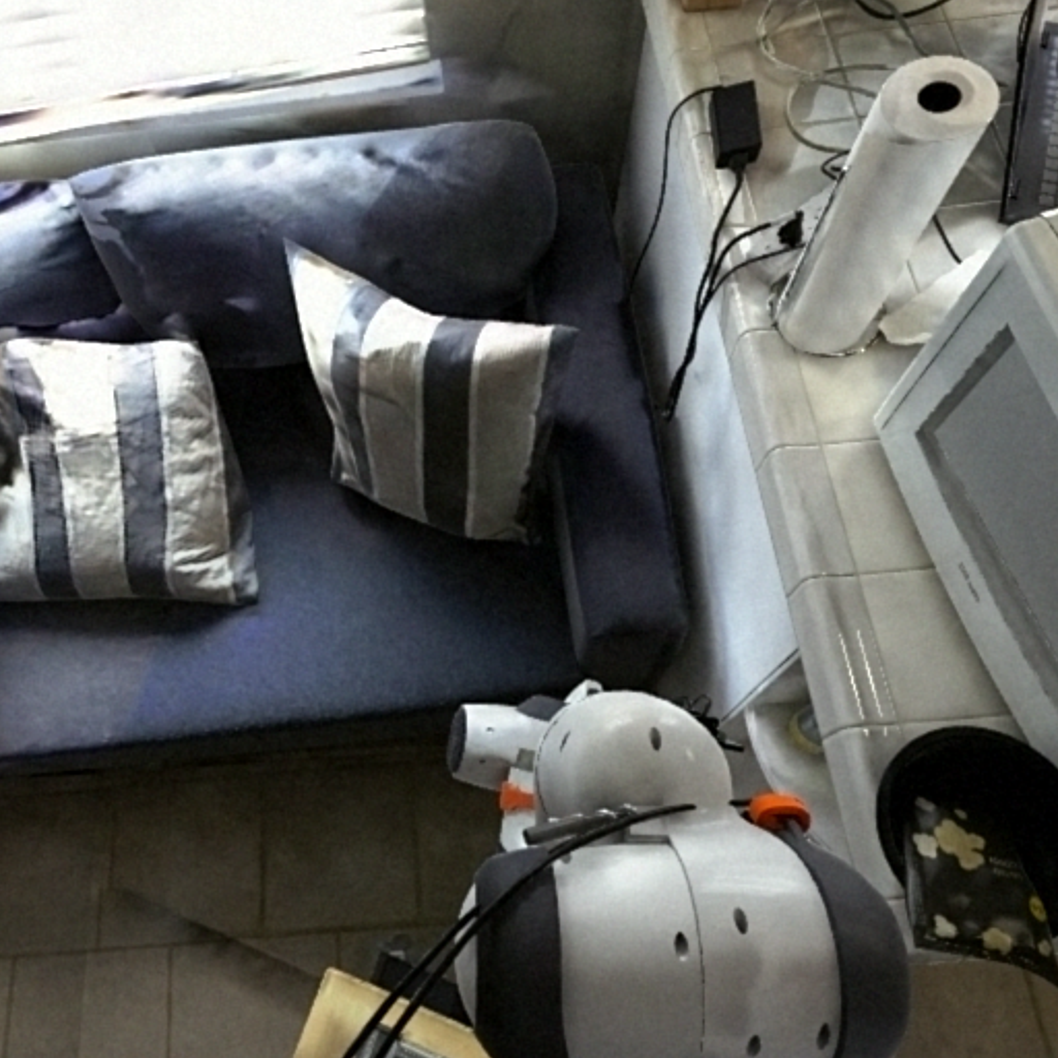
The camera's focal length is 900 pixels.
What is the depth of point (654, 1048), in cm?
40.4
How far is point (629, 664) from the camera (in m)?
1.380
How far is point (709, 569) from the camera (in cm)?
132.0
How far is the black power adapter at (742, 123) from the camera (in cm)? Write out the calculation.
True span ≈ 6.0 cm
Opposite edges: (711, 127), (760, 121)
Apparent span = sqrt((760 - 711)^2 + (127 - 121)^2) = 49 px
Depth = focal length * true span / apparent span = 900 * 6.0 / 49 = 110.2 cm
